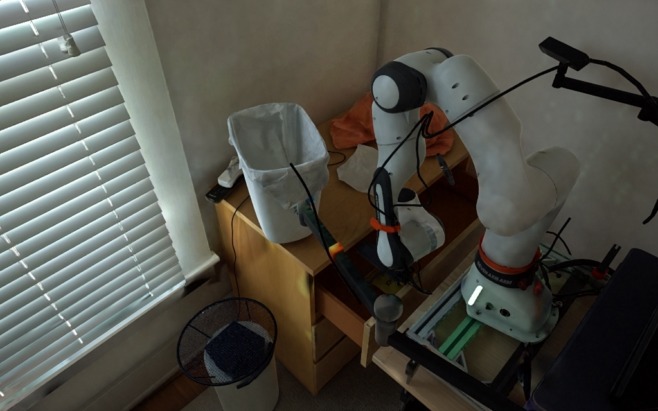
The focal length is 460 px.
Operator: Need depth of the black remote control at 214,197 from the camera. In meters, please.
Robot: 1.4m.
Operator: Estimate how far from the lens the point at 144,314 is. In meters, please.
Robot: 1.5m.
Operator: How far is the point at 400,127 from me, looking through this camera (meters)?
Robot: 1.0m.
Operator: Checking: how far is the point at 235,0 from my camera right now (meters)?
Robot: 1.2m.
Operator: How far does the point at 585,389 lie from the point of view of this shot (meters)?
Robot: 0.8m.
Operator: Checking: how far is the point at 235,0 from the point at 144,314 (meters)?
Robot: 1.0m.
